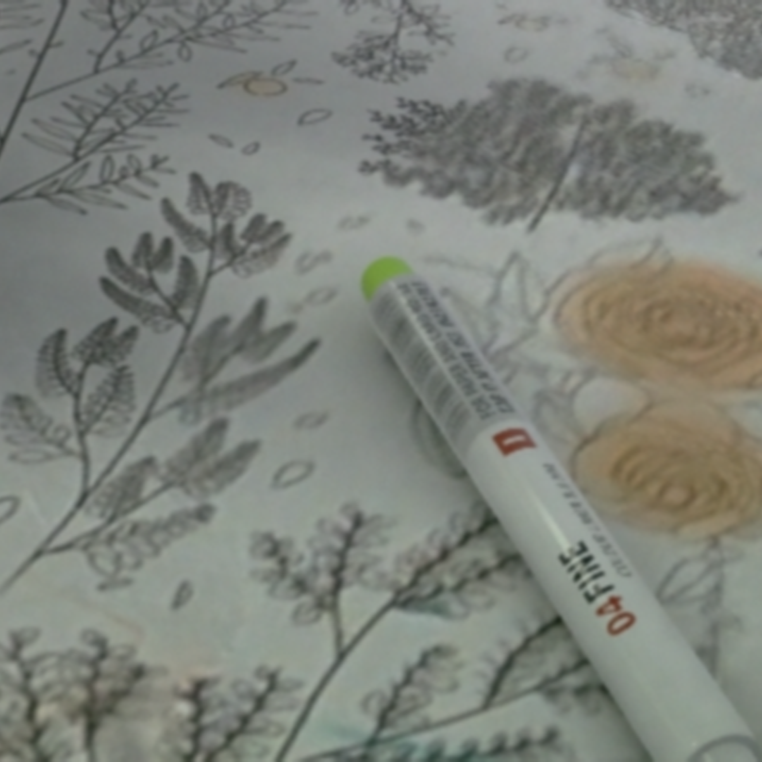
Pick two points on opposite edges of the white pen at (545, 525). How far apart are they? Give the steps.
Actual span ≈ 1.0 cm
Edge pixels: (516, 546), (585, 498)
Apparent span = √((585 - 516)² + (546 - 498)²) = 84 px
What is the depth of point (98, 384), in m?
0.288
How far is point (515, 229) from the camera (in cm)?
34.2
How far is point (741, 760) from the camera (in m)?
0.222
